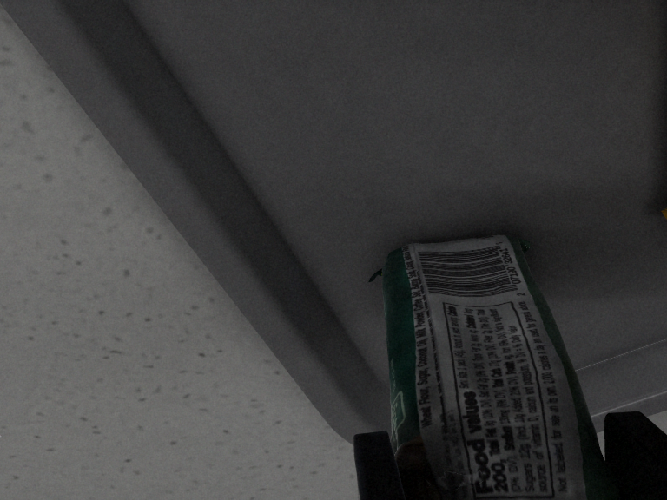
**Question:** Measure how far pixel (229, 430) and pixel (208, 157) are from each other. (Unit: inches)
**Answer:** 5.2 inches.

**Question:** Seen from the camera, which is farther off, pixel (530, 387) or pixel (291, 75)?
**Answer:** Pixel (291, 75).

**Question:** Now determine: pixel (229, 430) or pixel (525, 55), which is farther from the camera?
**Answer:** Pixel (229, 430).

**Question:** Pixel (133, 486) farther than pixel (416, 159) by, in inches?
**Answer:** 3.9 inches.

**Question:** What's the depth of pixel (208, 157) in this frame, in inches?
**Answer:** 8.7 inches.

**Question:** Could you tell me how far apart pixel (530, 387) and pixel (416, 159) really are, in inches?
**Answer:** 3.4 inches.

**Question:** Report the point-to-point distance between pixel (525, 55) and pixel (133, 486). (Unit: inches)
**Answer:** 9.1 inches.

